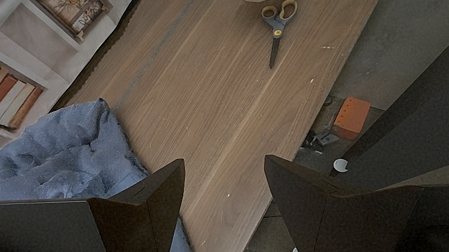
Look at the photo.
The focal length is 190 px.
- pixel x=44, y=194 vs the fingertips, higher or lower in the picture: Lower
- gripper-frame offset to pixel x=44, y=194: Left by 27.3 cm / down by 13.5 cm / forward by 14.8 cm
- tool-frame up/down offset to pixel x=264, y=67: Up by 5.5 cm
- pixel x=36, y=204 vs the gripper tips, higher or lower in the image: Lower
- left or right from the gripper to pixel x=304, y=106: Right
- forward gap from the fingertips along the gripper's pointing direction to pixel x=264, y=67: 35.9 cm
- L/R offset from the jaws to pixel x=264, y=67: Right by 11.4 cm
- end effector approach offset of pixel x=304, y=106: 26.4 cm
